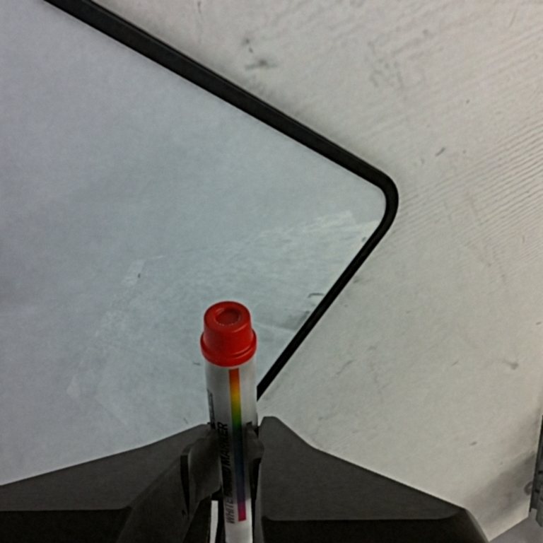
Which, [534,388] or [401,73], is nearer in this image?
[401,73]

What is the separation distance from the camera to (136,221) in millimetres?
204

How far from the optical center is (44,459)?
25.5 cm

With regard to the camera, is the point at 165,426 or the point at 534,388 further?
the point at 534,388

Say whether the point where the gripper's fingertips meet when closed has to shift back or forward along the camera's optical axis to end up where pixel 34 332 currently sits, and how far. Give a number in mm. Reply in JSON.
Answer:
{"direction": "forward", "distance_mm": 88}

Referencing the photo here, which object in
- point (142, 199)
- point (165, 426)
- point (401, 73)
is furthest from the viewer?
point (165, 426)

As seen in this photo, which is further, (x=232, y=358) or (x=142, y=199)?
(x=142, y=199)

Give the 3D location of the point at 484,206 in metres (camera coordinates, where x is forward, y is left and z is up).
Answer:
(0.289, -0.106, 0.032)

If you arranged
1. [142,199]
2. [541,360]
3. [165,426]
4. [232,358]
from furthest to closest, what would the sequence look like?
1. [541,360]
2. [165,426]
3. [142,199]
4. [232,358]

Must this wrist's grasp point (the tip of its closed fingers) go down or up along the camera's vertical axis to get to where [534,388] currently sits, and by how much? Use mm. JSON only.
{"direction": "down", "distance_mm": 50}

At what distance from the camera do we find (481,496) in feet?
1.759

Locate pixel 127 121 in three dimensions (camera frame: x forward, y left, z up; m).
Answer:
(0.181, 0.045, 0.047)

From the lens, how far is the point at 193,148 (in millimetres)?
196

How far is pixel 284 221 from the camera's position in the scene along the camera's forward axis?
0.233 metres

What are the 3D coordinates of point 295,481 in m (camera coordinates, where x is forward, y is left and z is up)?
(0.067, -0.003, -0.024)

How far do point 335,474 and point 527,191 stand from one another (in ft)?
0.870

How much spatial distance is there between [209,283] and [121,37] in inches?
4.00

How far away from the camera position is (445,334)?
0.344m

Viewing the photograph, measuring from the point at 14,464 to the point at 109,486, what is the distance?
0.218m

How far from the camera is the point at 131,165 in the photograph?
19.1 cm

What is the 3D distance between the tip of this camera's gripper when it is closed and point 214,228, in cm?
11.1

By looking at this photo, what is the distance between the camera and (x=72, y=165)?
7.17 inches

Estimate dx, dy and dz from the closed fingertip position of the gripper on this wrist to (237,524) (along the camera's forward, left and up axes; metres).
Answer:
(0.005, 0.000, -0.018)

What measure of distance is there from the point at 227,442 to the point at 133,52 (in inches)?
4.63

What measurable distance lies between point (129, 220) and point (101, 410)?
9.5 cm

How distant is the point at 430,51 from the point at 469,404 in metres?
0.274

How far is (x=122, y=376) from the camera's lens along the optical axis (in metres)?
0.245
